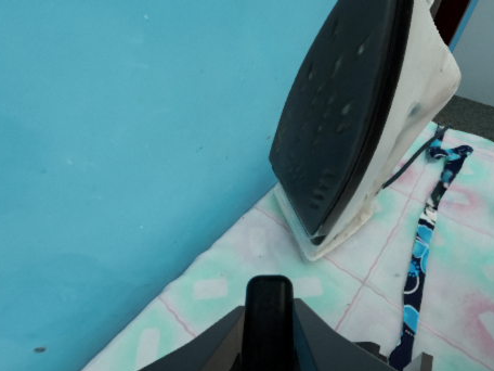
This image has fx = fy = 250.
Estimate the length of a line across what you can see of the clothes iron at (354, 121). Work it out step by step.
Real size ≈ 14.1 cm
Opposite edges: (293, 80), (403, 154)
Size in pixels = √((403 - 293)² + (154 - 80)²) = 133 px
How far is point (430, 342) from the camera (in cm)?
24.4
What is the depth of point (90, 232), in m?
0.207
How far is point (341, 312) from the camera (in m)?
0.261
